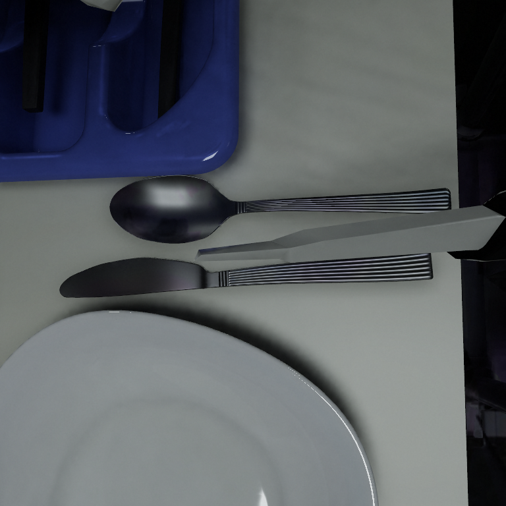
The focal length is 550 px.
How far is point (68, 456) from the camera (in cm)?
30.0
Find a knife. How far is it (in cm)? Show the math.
Position in the image: (157, 269)
Edges: (65, 280), (431, 261)
Span in the image = √((431 − 65)² + (280 − 261)²) = 366 px
Real span ≈ 20.4 cm
Distance = focal length × real span / span in the image = 550 × 20.4 / 366 = 30.7 cm
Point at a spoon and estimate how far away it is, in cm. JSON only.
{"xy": [172, 209], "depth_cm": 31.4}
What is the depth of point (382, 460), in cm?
28.0
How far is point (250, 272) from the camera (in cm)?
30.0
